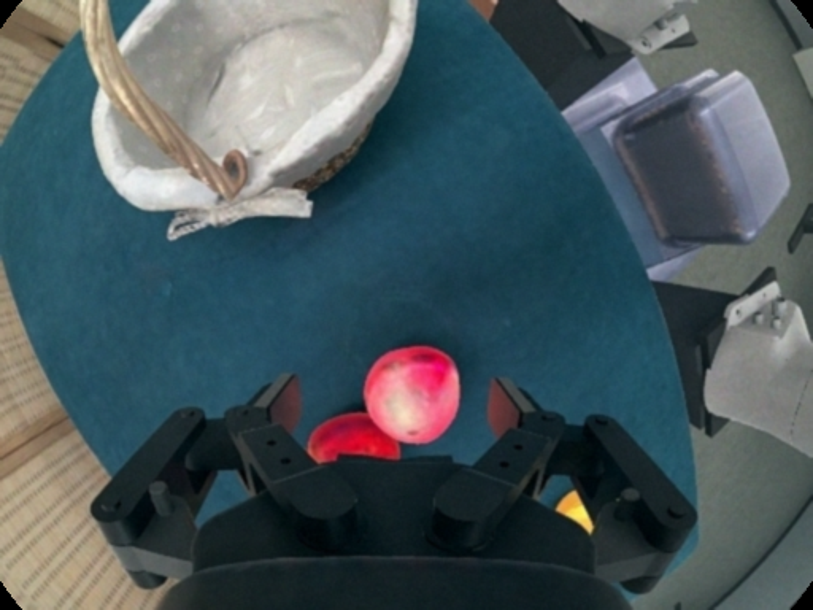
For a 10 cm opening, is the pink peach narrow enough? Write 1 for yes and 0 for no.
1
